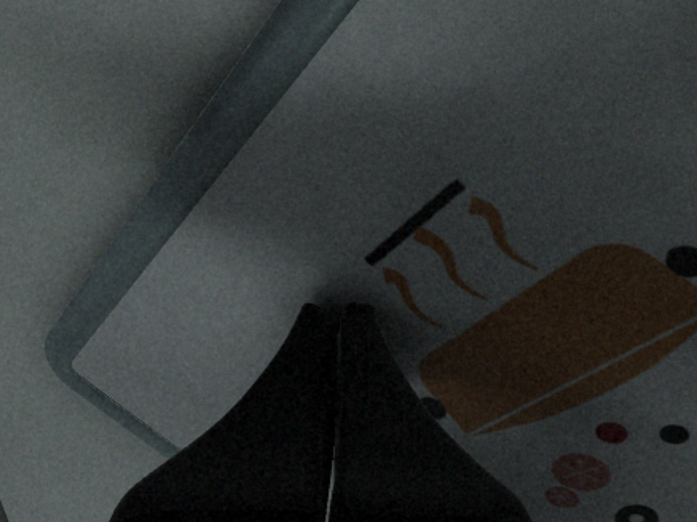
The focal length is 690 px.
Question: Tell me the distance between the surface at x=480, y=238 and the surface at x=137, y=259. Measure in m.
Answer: About 0.08 m

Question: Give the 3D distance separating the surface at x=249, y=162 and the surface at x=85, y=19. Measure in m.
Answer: About 0.04 m

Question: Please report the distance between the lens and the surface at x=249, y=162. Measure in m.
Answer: About 0.13 m

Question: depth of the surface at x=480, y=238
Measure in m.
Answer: About 0.12 m

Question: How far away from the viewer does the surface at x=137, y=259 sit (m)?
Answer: About 0.15 m

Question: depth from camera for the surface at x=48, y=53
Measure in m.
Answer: About 0.14 m

